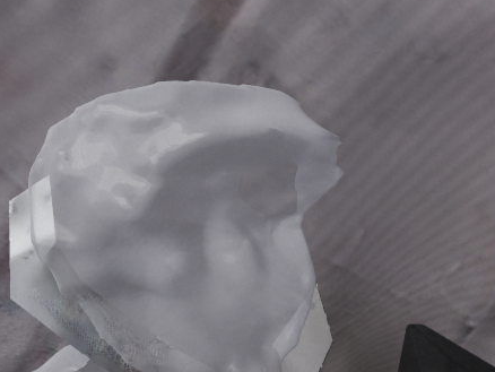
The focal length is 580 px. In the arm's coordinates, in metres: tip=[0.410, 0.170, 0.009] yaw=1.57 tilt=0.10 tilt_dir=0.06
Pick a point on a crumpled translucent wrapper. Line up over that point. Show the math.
Crumpled translucent wrapper: pixel (200, 195)
Where the gripper would land: (173, 306)
Gap right in the picture ≈ 0.005 m
Gap up in the picture ≈ 0.021 m
Picture right, in the arm's axes = (cos(yaw), sin(yaw)) = (cos(1.57), sin(1.57)) = (0.001, 1.000)
Picture up, in the arm's axes = (-sin(yaw), cos(yaw)) = (-1.000, 0.001)
Move = gap right * picture right + gap up * picture up = 0.005 * (0.001, 1.000) + 0.021 * (-1.000, 0.001) = (-0.021, 0.005) m
New position = tip + move = (0.410, 0.170) + (-0.021, 0.005) = (0.389, 0.175) m
Length of the move = sqrt((-0.021)^2 + 0.005^2) = 0.022 m
Lined up before the move (within 0.02 m)? 0.022 >= 0.02, so no
